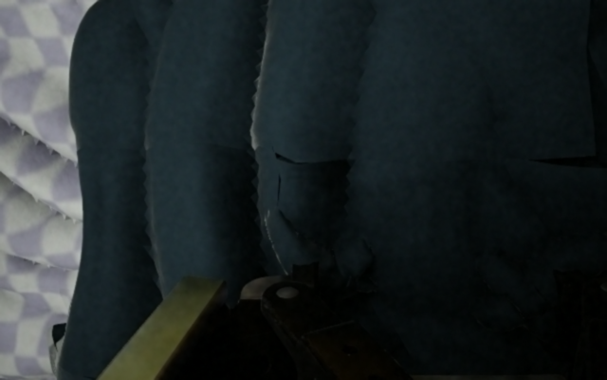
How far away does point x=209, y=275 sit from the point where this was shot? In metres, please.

0.149 m.

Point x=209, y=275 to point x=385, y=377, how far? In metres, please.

0.073 m.

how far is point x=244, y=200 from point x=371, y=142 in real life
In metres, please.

0.041 m.

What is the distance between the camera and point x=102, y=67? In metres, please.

0.171 m.

